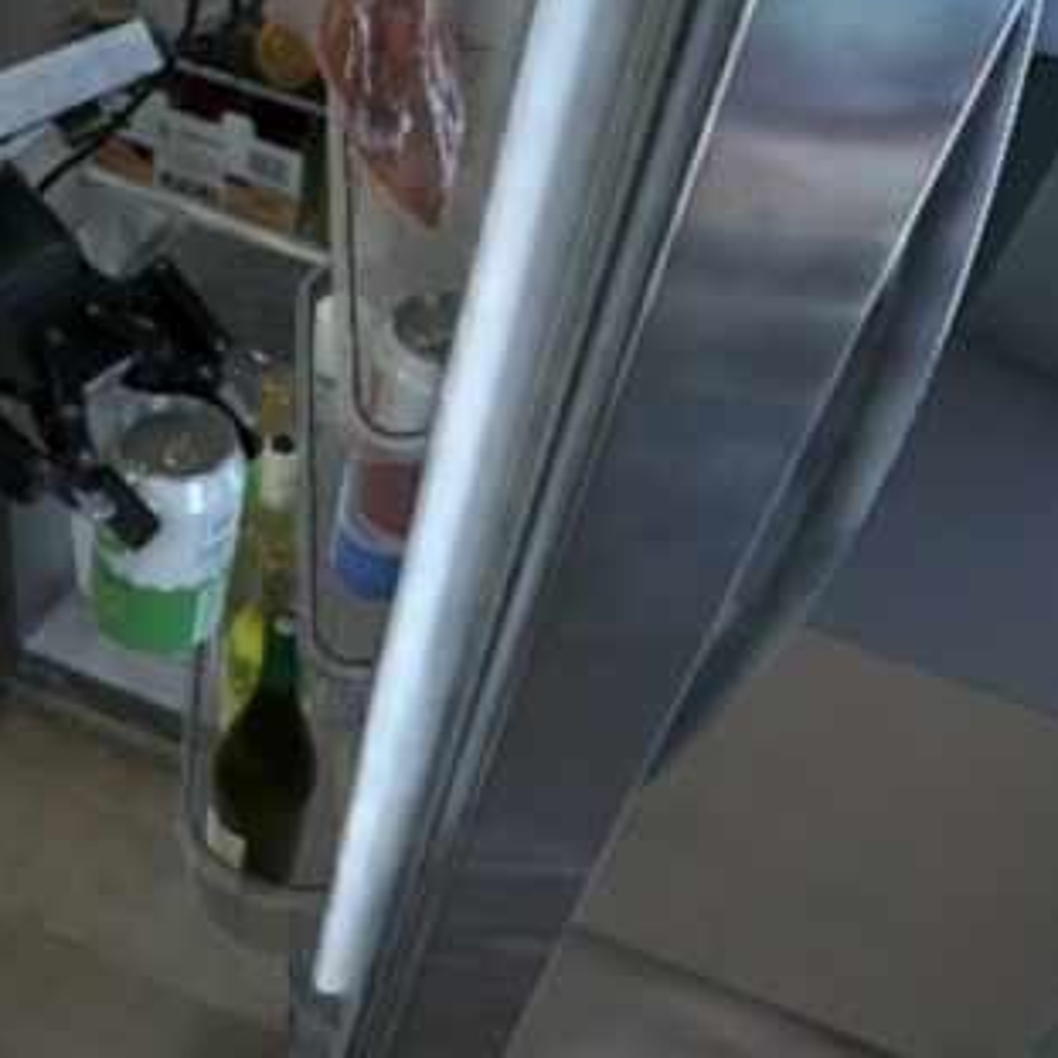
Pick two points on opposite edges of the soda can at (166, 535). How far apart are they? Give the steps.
True span ~ 12.5 cm
Edges: (157, 653), (177, 395)
Span in pixels = sqrt((177 - 157)**2 + (653 - 395)**2) = 259 px
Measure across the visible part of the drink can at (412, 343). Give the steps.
True span ~ 6.9 cm
Edges: (393, 431), (423, 293)
Span in pixels = sqrt((423 - 393)**2 + (431 - 293)**2) = 141 px
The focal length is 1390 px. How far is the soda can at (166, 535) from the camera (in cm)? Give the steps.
Depth = focal length * true span / span in pixels = 1390 * 12.5 / 259 = 67.1 cm
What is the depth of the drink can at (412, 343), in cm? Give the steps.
Depth = focal length * true span / span in pixels = 1390 * 6.9 / 141 = 68.0 cm
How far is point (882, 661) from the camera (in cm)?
131.2
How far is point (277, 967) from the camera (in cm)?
168.9
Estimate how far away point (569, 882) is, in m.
0.875
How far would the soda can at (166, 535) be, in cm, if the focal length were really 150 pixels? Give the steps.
Depth = focal length * true span / span in pixels = 150 * 12.5 / 259 = 7.2 cm
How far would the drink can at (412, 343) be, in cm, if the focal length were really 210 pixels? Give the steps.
Depth = focal length * true span / span in pixels = 210 * 6.9 / 141 = 10.3 cm
